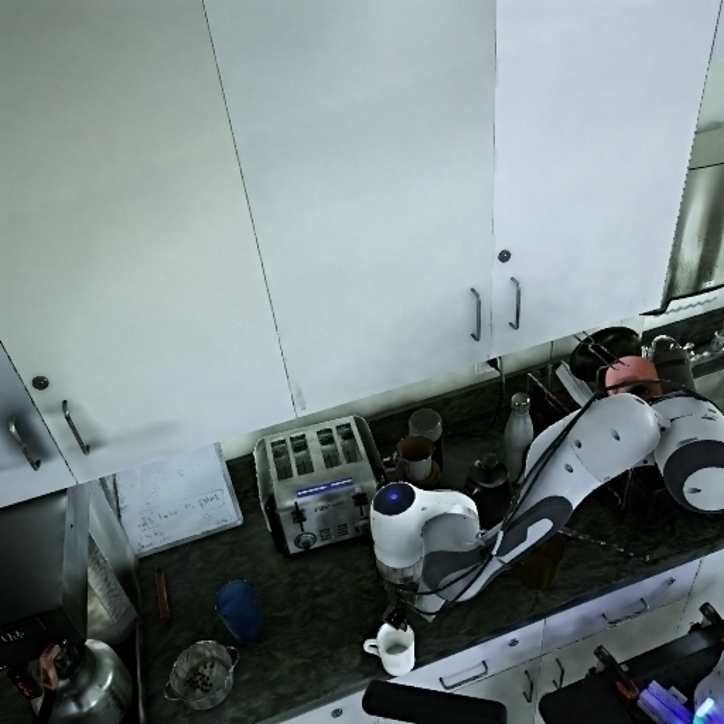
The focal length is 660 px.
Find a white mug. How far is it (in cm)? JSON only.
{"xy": [400, 656], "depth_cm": 124.2}
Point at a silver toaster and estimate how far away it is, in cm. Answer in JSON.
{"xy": [304, 502], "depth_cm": 145.0}
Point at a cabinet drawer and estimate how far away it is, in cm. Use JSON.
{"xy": [605, 615], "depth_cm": 148.0}
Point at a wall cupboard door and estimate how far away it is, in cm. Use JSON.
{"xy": [594, 122], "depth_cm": 109.0}
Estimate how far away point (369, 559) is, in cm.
151.4
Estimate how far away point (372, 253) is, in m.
1.09
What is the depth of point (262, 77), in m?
0.89
